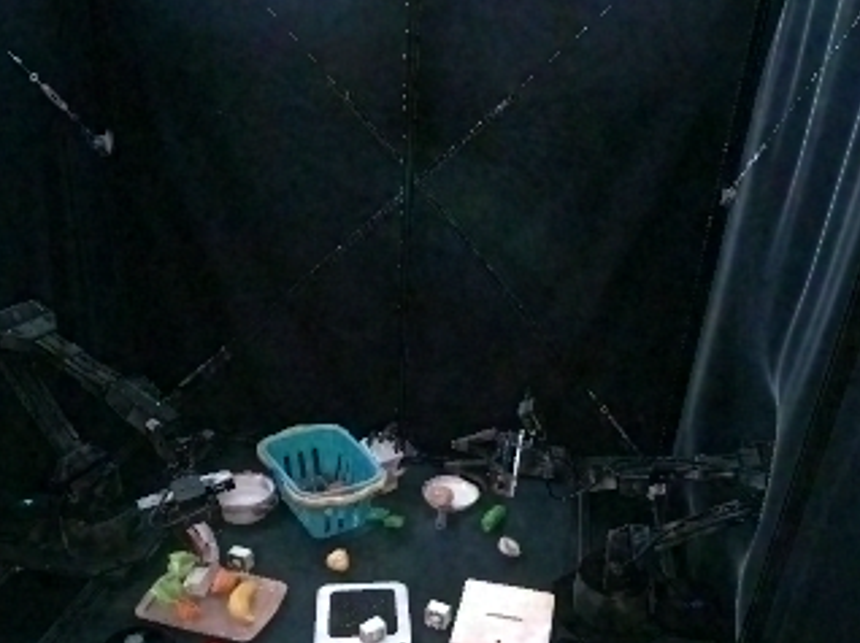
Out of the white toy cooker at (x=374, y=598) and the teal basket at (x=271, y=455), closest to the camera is the white toy cooker.
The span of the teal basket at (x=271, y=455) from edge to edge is 0.18 metres.
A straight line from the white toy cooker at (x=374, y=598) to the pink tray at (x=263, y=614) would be 0.19 metres long.
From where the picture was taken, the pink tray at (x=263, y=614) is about 1.30 metres away.
